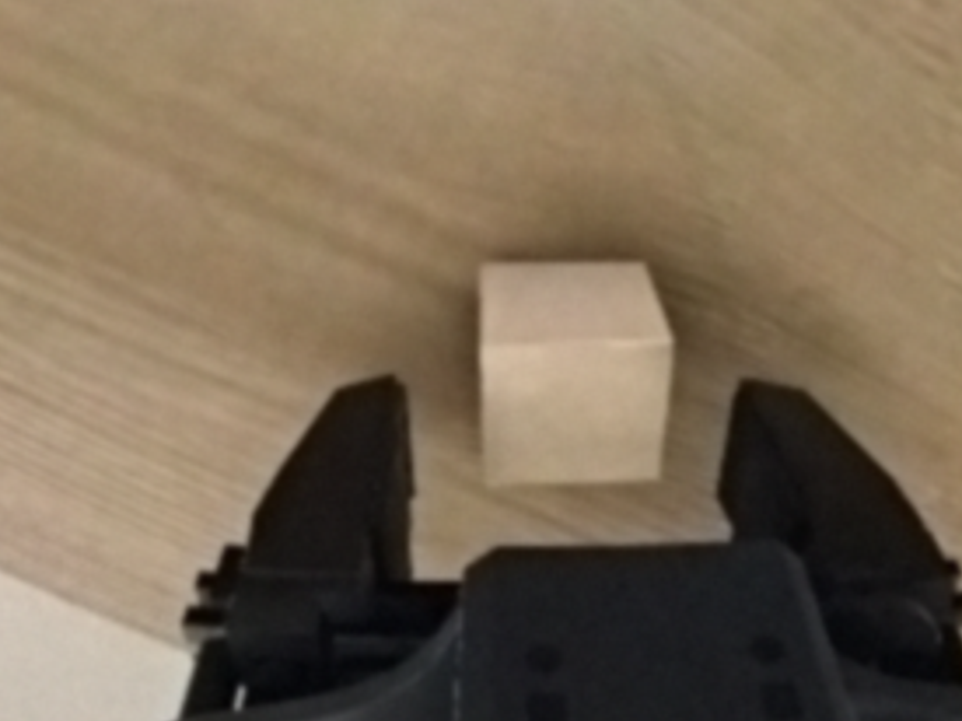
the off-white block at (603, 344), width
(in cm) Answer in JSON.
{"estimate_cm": 3.0}
